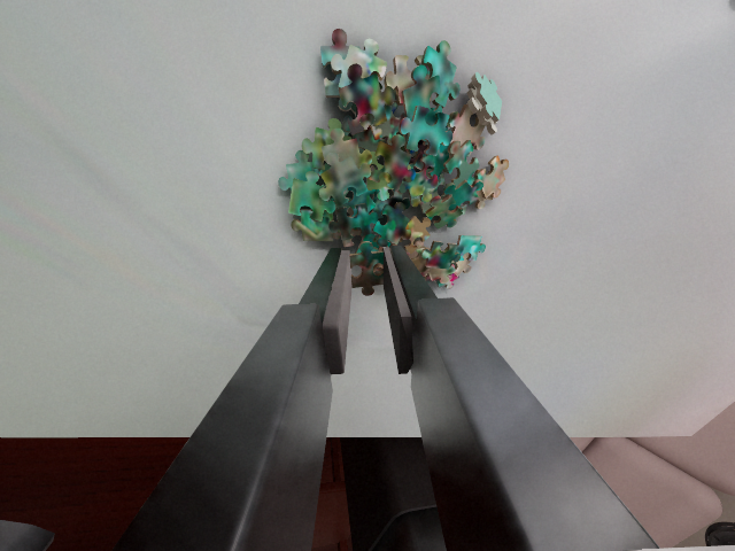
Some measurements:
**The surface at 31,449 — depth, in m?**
Around 0.907 meters.

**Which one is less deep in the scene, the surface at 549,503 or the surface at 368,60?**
The surface at 549,503 is closer.

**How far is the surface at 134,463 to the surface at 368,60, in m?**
Somewhere around 1.837 meters.

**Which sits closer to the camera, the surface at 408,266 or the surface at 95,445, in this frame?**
The surface at 408,266 is closest.

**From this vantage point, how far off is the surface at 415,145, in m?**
About 0.080 meters from the camera.

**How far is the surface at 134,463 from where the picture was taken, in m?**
It's roughly 1.066 meters from the lens.

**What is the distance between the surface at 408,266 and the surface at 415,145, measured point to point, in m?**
roughly 0.050 meters

